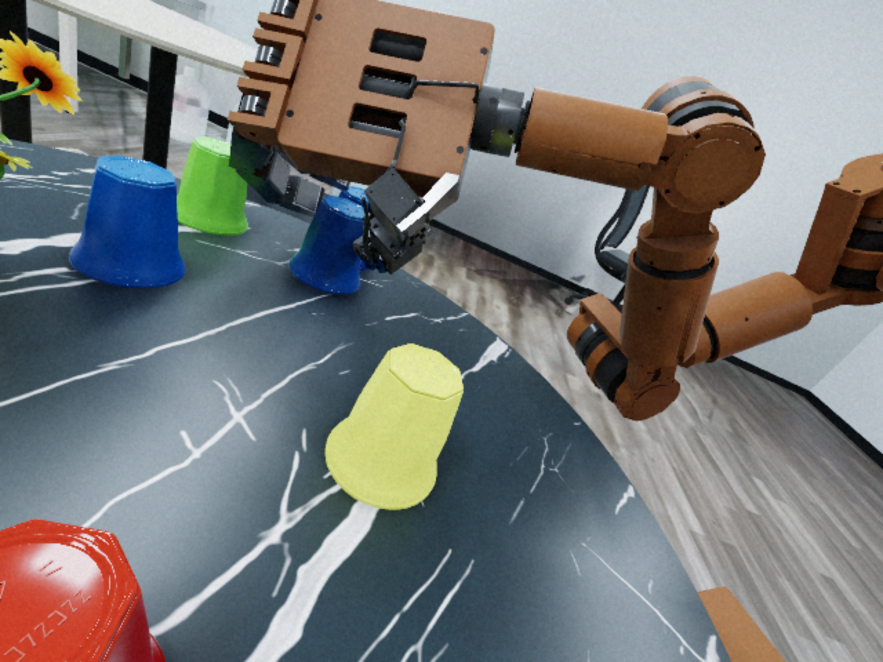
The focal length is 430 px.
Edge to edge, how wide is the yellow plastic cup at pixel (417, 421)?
58mm.
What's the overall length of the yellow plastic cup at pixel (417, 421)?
96mm.
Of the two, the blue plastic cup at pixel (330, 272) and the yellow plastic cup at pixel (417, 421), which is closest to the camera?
The yellow plastic cup.
